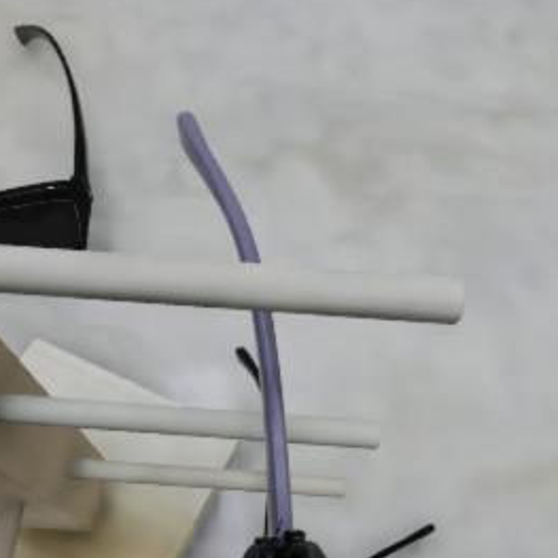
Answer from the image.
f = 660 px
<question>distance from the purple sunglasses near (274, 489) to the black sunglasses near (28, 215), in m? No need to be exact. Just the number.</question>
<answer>0.21</answer>
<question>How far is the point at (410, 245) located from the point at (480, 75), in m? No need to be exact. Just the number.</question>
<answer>0.12</answer>
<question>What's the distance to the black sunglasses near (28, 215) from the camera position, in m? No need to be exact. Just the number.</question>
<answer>0.27</answer>
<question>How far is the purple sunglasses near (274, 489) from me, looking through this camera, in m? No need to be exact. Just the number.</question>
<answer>0.09</answer>
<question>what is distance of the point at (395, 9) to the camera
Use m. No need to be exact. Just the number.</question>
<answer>0.39</answer>
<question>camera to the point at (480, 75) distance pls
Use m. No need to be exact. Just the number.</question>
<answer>0.37</answer>
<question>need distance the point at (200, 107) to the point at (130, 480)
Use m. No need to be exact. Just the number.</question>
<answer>0.22</answer>
